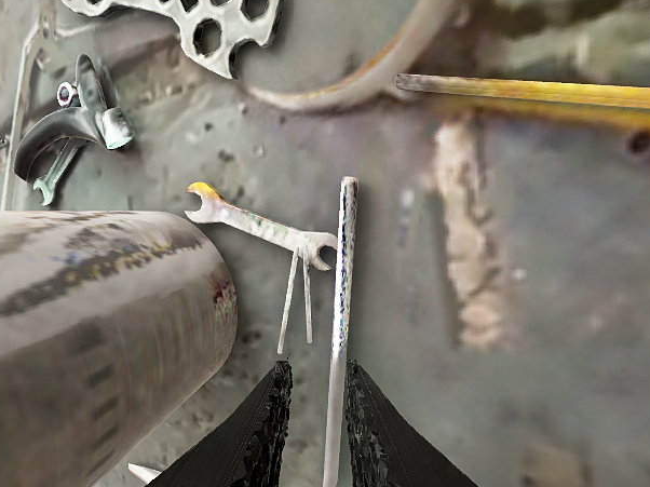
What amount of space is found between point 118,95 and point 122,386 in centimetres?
16.1

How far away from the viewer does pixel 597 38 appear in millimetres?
92

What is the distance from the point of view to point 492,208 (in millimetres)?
107

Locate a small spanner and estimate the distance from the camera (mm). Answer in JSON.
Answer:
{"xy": [213, 207], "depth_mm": 141}

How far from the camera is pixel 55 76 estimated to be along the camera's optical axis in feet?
0.559

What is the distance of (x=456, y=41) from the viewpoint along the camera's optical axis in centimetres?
10.4

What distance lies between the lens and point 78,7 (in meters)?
0.151

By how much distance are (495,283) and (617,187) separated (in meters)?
0.050

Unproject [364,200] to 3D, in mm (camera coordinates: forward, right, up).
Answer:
(121, 18, 19)

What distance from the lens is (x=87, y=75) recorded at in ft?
0.487

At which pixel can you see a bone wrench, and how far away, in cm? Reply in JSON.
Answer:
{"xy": [259, 29], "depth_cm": 12.0}

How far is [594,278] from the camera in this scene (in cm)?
10.0

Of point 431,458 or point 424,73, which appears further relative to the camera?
point 424,73

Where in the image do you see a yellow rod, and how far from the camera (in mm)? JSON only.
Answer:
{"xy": [478, 89], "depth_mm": 94}

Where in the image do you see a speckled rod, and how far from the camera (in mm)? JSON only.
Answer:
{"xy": [351, 217], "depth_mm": 114}

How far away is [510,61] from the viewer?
0.327 feet

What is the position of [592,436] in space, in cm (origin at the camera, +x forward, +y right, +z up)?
(10.7, 10.4, -7.5)

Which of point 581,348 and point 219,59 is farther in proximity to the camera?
point 219,59

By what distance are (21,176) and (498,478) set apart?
1.094ft

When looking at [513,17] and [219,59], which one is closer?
[513,17]

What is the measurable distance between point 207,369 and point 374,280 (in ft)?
0.303
